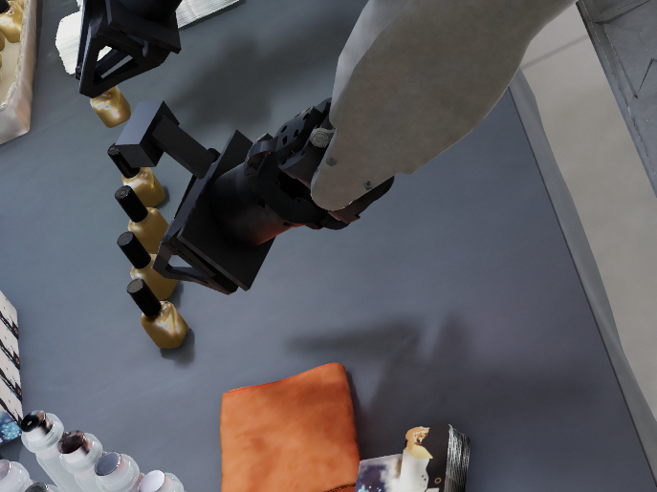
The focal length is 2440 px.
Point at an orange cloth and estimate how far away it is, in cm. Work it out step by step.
Pixel: (311, 466)
Edges: (222, 468), (358, 446)
Size in the image = sqrt((358 - 222)^2 + (468 - 446)^2) = 138 px
Real size ≈ 10.3 cm
Depth = focal length * real size / size in the image = 2440 * 10.3 / 138 = 182.1 cm
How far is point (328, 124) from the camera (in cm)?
161.6
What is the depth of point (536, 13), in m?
1.535
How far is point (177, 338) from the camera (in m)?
1.910
